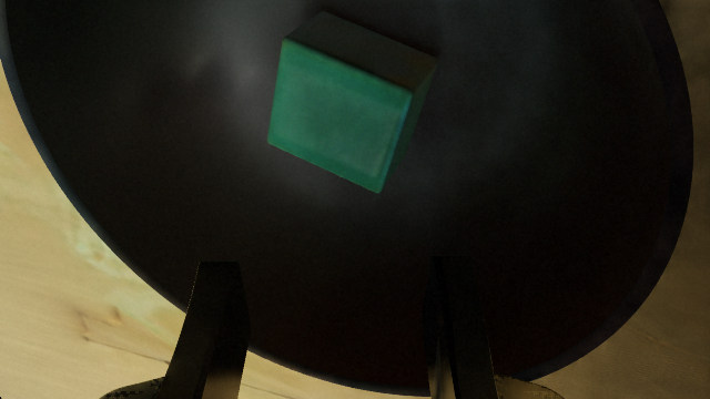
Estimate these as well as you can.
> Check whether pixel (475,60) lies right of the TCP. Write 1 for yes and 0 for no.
1
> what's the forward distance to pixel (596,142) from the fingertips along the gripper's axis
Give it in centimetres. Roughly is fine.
around 5 centimetres
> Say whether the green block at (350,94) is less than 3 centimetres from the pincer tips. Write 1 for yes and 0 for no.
0
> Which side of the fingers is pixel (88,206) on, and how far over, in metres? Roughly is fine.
left: 0.08 metres
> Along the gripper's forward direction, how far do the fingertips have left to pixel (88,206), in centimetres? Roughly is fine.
around 6 centimetres
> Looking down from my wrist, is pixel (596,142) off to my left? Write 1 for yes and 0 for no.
0
